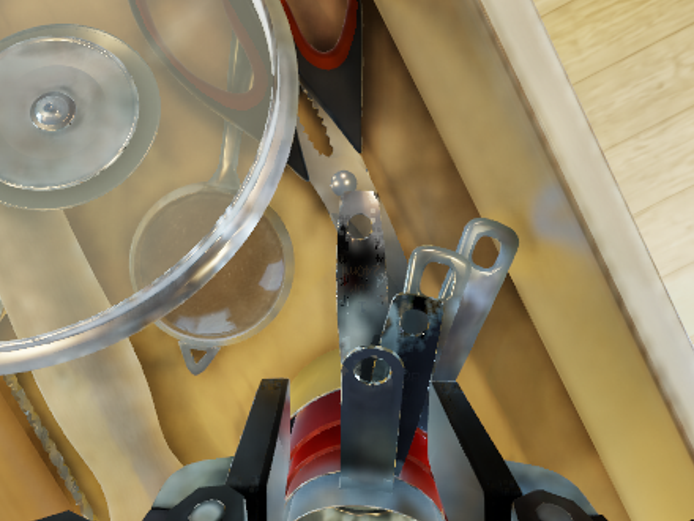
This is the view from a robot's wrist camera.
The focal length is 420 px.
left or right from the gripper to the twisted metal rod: left
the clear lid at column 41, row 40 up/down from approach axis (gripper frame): up 11 centimetres
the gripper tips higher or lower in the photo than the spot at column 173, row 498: higher
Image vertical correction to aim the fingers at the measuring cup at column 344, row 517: down
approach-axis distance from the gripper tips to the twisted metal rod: 9 centimetres
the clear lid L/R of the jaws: left
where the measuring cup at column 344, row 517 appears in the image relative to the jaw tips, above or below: below
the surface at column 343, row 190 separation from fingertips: 10 centimetres
